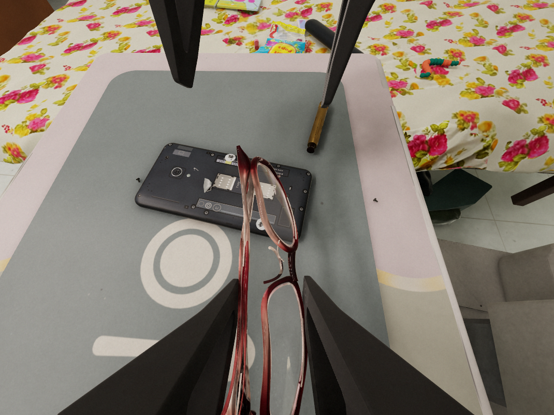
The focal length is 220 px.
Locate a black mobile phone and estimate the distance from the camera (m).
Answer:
(170,180), 0.196 m

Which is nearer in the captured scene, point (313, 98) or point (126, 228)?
point (126, 228)

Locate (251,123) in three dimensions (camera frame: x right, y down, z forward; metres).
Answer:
(-0.030, -0.094, 0.244)

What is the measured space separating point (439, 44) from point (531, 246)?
0.795m

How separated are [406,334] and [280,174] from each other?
0.160m

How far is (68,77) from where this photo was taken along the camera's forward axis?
0.585 metres

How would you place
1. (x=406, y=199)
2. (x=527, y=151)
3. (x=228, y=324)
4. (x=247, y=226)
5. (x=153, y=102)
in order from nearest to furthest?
(x=228, y=324), (x=247, y=226), (x=406, y=199), (x=153, y=102), (x=527, y=151)

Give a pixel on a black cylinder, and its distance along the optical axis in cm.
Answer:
[325,32], 61.8 cm

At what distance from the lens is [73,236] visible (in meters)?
0.177

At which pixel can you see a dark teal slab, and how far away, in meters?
(466,193), 0.811 meters

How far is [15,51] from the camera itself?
63.0 centimetres

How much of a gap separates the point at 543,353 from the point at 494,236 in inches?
29.13

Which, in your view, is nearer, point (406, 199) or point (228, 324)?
point (228, 324)

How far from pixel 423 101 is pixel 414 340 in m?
0.566

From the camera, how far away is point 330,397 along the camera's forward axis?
7.7cm

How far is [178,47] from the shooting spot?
0.099 m

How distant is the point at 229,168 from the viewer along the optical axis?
0.673ft

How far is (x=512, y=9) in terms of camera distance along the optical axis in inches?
29.28

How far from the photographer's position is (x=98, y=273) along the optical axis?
6.48 inches

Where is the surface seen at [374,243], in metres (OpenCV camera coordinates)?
(0.082, 0.032, 0.190)
